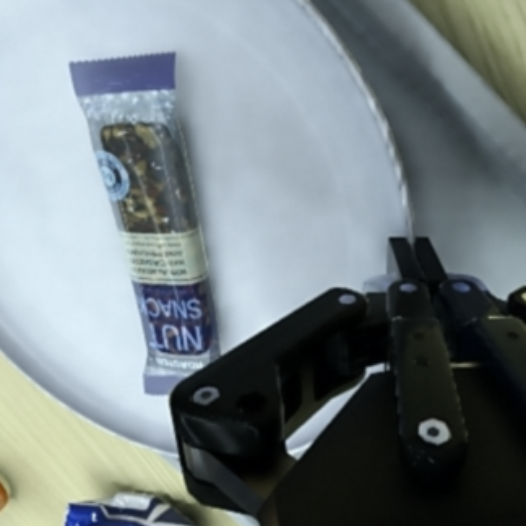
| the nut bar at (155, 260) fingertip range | 10.9 centimetres |
